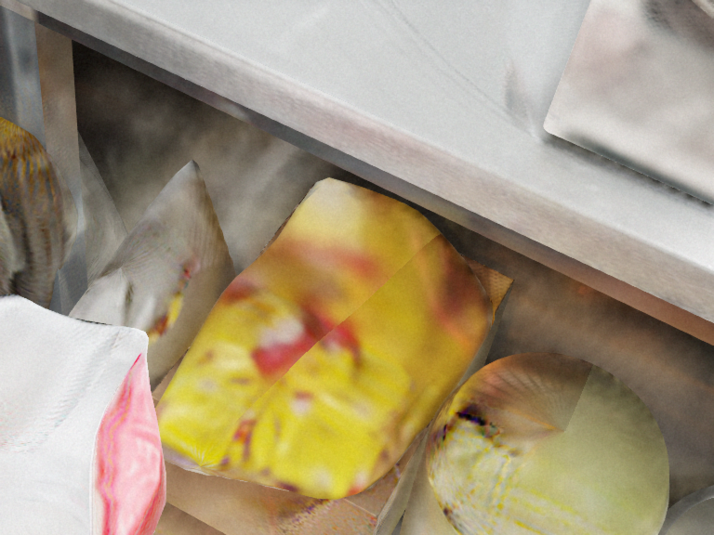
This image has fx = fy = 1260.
Which object lies further away from the lens, pixel [478, 506] or pixel [347, 7]?
pixel [478, 506]
What's the distance to pixel [577, 196] from the camera position in inches? Roughly is fine. Just the number.
28
I'm wondering how far pixel [583, 495] is from pixel [347, 7]. Give it in inches. Roughly is fine. Just the number.
19
Could you check if pixel [429, 306] is closer to the camera than 28 in? Yes or no?
No
how far away is pixel [583, 495] from the camera in this shot
Give it in inches. Roughly is fine. Just the number.
42
Pixel [253, 487] is how far from the camera in inches? Roughly is fine. Just the number.
46
